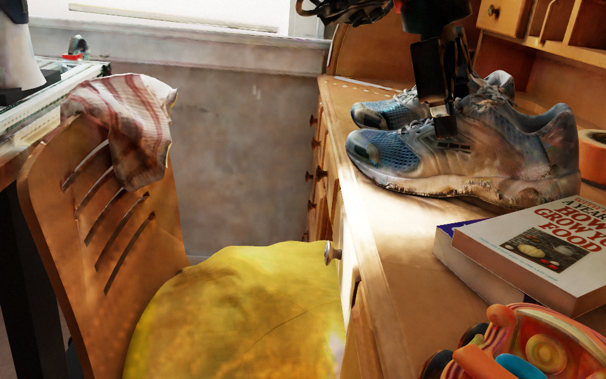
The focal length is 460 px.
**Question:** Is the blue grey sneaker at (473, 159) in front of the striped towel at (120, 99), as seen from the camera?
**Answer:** yes

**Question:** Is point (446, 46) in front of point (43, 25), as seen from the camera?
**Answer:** yes

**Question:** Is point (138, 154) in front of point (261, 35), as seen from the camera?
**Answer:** yes

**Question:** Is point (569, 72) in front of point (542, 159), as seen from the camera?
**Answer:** no

